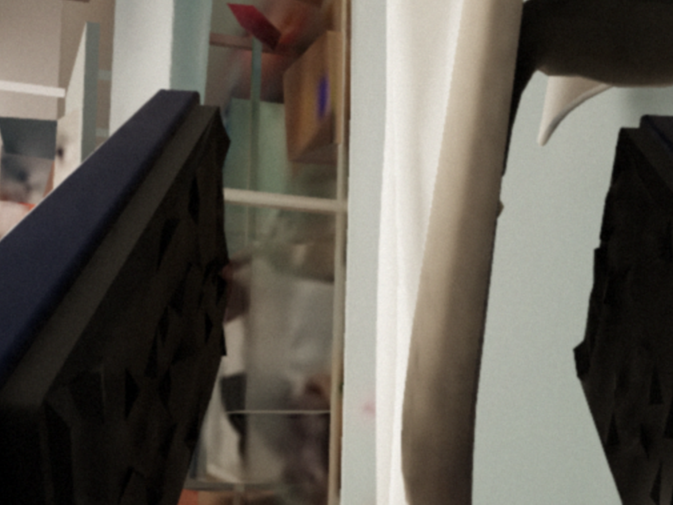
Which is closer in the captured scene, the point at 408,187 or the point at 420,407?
the point at 420,407

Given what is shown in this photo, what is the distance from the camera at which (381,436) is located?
8.87 inches

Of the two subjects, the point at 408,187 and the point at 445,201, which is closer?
the point at 445,201

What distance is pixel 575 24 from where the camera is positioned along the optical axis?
0.492ft

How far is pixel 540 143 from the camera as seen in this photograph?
58.4 cm

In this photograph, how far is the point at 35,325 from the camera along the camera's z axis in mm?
47

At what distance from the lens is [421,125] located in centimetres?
8.2

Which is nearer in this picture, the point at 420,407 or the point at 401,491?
the point at 420,407

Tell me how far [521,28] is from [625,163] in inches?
2.72

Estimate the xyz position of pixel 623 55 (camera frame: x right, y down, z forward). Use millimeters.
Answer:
(45, -31, 156)

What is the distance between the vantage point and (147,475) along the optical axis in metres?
0.063

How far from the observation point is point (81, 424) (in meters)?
0.047

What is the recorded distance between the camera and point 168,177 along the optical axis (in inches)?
2.70

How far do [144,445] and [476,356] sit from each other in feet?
0.070

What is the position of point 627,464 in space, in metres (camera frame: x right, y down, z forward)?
(0.022, 0.016, 0.075)

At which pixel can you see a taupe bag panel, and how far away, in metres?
(477, 41), 0.059 metres

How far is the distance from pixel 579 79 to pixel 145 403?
20.17 inches
